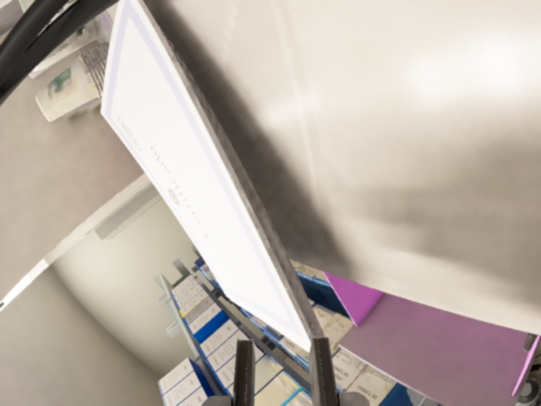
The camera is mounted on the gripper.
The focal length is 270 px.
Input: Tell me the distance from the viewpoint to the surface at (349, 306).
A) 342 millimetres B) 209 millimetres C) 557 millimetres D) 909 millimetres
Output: C)
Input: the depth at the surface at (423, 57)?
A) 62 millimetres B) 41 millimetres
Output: A)
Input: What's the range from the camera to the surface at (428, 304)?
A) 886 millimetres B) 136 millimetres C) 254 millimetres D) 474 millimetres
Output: B)
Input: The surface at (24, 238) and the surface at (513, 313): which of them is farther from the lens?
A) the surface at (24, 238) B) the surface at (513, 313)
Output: A)
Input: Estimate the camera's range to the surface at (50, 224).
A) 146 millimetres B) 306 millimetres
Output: B)
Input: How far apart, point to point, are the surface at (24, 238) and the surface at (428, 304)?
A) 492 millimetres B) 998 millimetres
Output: A)
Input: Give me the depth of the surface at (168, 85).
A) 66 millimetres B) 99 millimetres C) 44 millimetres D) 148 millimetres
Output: D)
